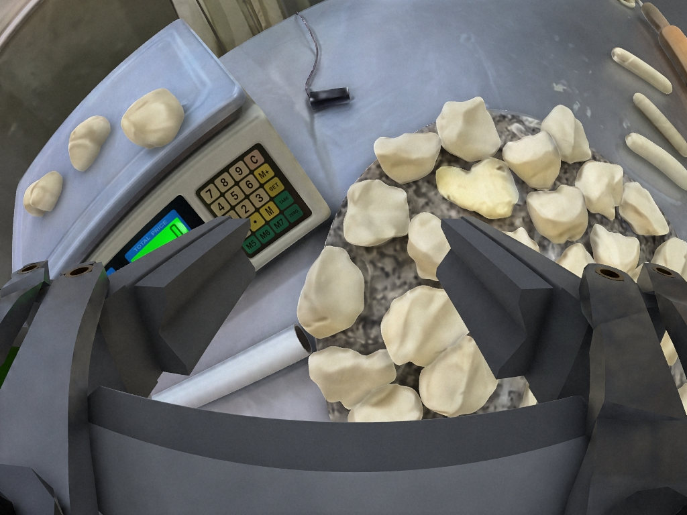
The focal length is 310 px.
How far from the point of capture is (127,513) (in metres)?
0.013

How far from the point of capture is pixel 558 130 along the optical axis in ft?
0.670

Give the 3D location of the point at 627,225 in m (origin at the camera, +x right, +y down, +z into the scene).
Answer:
(0.264, -0.030, 0.205)

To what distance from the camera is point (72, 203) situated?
209 millimetres

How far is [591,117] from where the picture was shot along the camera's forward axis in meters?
0.257

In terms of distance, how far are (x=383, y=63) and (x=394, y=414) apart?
0.359m

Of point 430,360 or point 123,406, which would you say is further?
point 430,360

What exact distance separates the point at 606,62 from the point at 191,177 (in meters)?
0.544

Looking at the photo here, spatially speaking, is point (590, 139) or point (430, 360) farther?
point (590, 139)

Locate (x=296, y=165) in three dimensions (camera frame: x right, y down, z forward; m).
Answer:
(-0.036, -0.072, 0.235)

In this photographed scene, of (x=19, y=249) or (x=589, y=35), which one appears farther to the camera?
(x=589, y=35)

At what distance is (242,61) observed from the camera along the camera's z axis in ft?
1.214

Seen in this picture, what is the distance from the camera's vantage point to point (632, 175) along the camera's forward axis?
231 millimetres

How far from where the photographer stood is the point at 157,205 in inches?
8.36

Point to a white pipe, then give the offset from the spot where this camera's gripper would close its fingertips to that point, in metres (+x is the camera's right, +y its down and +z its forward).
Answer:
(245, 371), offset (-0.078, 0.095, 0.114)

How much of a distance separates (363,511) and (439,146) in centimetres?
25.1

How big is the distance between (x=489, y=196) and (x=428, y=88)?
157mm

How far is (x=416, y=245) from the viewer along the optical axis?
0.678 feet
